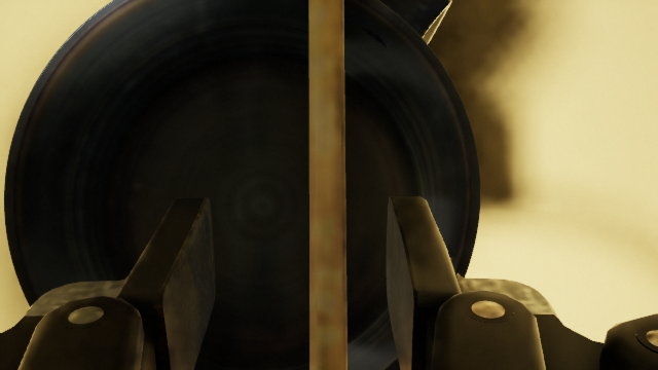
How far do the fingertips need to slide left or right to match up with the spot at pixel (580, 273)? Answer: Maybe 8.0cm right.
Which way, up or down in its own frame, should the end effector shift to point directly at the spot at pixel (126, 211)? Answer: The gripper should go down.
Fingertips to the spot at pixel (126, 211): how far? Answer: Distance is 8.7cm.
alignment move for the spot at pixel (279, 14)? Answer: Go 0.9cm left and 3.4cm up.
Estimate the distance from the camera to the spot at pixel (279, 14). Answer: About 17.5cm from the camera.
